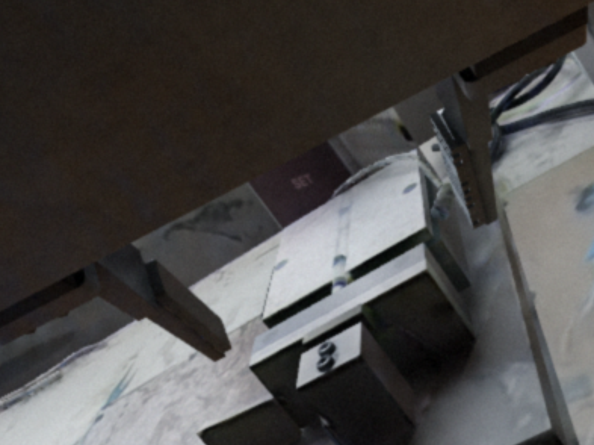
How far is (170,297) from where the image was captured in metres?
0.209

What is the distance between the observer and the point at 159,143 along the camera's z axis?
0.140 m

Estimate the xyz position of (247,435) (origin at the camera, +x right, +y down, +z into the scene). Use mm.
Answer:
(-23, 97, 380)

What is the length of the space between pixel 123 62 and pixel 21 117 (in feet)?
0.056

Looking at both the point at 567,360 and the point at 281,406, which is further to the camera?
the point at 281,406

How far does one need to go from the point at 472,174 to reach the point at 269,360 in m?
0.187

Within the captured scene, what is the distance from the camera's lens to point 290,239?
1.605 feet

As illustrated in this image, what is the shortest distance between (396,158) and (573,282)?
0.497 ft

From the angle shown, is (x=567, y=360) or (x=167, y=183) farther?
(x=567, y=360)

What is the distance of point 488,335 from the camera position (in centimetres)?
35.7

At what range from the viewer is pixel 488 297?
0.383 meters

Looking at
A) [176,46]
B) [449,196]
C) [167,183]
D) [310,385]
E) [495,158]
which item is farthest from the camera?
[495,158]

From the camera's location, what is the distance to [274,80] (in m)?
0.138

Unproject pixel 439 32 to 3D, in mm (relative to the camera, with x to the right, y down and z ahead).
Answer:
(24, -32, 143)

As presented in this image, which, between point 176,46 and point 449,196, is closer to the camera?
point 176,46

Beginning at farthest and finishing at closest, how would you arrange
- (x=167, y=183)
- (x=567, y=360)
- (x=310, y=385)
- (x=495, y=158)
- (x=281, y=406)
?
(x=495, y=158), (x=281, y=406), (x=310, y=385), (x=567, y=360), (x=167, y=183)

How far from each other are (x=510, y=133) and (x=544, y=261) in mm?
199

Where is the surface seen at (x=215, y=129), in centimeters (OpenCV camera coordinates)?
(-1.4, -1.6, 14.2)

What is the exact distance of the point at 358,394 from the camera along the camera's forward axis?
0.331 m

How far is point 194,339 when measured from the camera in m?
0.229

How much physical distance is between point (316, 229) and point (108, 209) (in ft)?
1.086

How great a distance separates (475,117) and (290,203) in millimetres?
392

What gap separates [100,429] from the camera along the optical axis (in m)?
0.560
